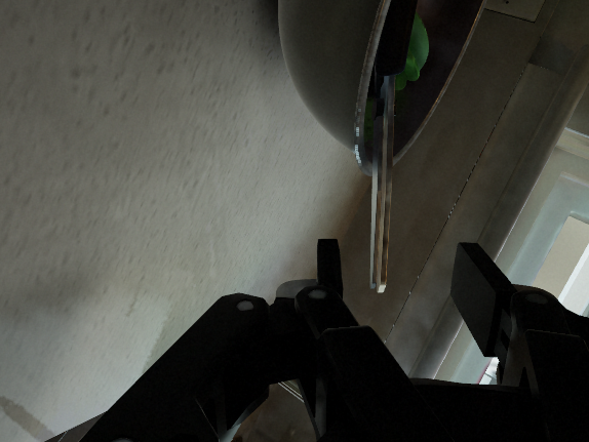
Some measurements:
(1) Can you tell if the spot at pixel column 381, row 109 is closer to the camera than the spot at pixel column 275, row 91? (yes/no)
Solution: yes
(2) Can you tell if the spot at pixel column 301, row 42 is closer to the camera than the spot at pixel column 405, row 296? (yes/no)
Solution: yes
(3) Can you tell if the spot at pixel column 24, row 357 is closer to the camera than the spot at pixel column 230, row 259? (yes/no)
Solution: yes
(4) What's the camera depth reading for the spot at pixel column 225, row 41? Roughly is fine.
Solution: The spot at pixel column 225, row 41 is at a depth of 23 cm.
